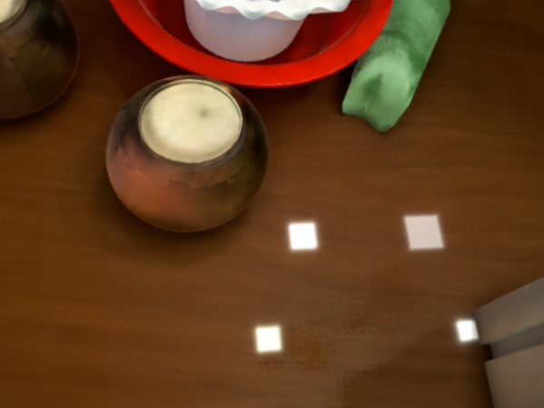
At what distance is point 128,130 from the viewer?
0.803 feet

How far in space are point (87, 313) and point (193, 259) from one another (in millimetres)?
53

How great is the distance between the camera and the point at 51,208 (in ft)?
0.924

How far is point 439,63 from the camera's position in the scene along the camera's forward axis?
1.147 feet

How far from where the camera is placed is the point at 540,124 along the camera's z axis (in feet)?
1.125

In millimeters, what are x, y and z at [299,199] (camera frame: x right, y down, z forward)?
(14, -2, 302)

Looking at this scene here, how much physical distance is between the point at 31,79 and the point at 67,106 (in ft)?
0.129

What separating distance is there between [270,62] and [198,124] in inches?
3.79

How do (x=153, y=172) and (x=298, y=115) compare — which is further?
(x=298, y=115)

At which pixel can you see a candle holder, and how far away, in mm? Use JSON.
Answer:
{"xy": [43, 66], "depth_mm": 265}

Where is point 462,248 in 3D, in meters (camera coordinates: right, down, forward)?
(0.098, 0.023, 0.305)

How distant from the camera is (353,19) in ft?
1.014

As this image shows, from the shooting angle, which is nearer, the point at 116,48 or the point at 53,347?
the point at 53,347

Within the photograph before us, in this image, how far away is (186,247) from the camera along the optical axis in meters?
0.284

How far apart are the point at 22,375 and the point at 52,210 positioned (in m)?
0.075

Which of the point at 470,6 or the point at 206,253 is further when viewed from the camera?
the point at 470,6

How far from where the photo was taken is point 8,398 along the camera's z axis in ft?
0.813

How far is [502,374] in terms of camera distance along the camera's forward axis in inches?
10.53
